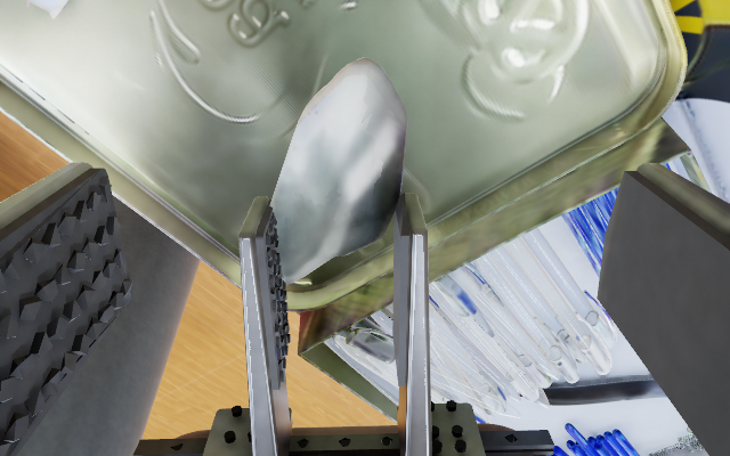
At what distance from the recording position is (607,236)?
0.308 ft

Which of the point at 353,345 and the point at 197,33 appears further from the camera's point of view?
the point at 353,345

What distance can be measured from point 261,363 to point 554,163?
16.0 cm

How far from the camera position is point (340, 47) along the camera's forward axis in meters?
0.210

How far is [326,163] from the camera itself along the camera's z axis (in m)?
0.137

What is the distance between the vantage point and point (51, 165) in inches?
44.28

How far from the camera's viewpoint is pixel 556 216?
22.5 cm

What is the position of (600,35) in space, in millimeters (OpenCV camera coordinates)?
(92, -75, 208)

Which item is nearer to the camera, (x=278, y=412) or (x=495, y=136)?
(x=278, y=412)

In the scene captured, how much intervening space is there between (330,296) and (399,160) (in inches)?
6.26

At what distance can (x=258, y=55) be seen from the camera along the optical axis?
0.212m

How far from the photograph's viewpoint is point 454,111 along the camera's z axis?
0.229 m

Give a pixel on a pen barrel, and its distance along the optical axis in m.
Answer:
(554, 271), 0.277 m

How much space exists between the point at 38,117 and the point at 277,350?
0.155 m

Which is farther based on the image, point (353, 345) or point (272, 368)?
point (353, 345)

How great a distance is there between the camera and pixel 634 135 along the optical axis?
0.221m

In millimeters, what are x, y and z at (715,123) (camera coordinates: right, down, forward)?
(155, -46, 236)

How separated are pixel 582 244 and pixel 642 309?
20.6cm
